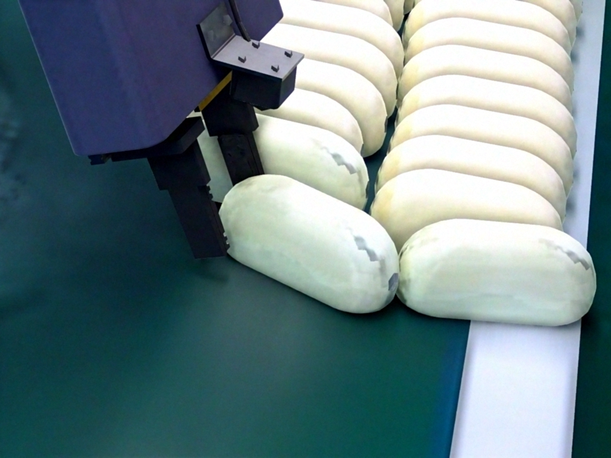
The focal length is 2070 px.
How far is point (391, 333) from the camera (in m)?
0.951
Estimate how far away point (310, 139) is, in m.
1.002
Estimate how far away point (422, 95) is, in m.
1.068
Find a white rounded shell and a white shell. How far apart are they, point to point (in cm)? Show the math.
White rounded shell: at (304, 248), depth ≈ 95.4 cm
White shell: at (537, 290), depth ≈ 95.7 cm
Gap across the image ≈ 10.9 cm
Depth gap = 95.7 - 95.4 = 0.3 cm
Straight-line distance = √(gap across the image² + depth gap²) = √(10.9² + 0.3²) = 10.9 cm
